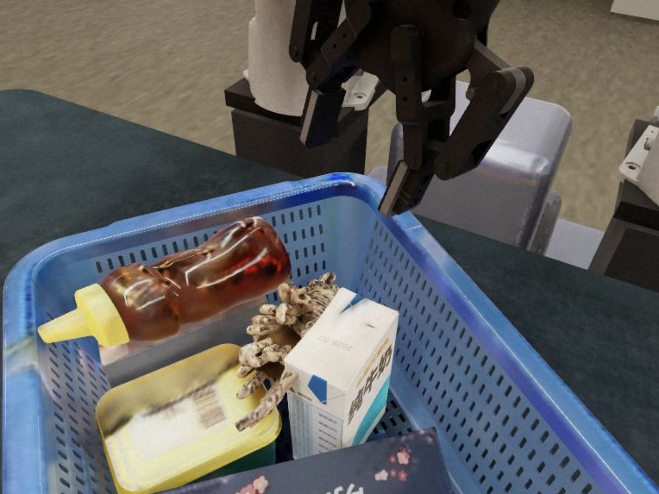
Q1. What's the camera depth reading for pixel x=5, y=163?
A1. 24.2 inches

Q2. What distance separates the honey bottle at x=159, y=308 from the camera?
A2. 12.2 inches

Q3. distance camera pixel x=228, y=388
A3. 13.0 inches

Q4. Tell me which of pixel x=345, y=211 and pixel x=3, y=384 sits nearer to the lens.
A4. pixel x=3, y=384

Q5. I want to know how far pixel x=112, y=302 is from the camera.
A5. 12.0 inches

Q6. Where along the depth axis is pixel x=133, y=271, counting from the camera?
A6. 12.4 inches

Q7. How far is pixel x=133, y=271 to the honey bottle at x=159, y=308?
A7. 1.1 inches

